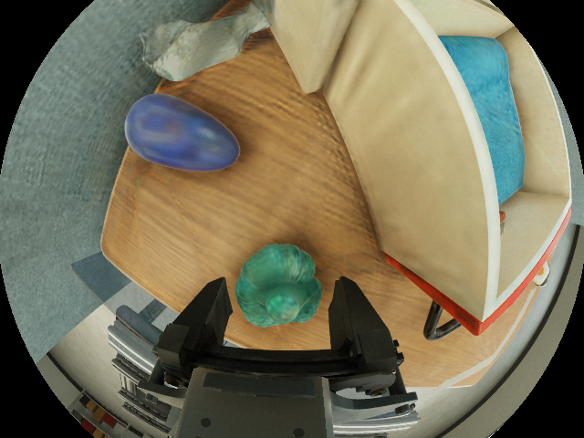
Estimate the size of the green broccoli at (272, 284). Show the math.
Real size ≈ 4.6 cm
Edges: (234, 289), (317, 279)
Size in the image = √((317 − 234)² + (289 − 279)²) = 84 px
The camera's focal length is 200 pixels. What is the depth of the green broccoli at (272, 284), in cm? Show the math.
Depth = focal length × real size / size in the image = 200 × 4.6 / 84 = 11.0 cm
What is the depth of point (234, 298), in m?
0.129
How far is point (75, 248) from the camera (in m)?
0.104
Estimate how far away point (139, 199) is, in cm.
11.8
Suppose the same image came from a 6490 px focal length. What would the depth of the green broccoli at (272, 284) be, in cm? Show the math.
Depth = focal length × real size / size in the image = 6490 × 4.6 / 84 = 355.4 cm
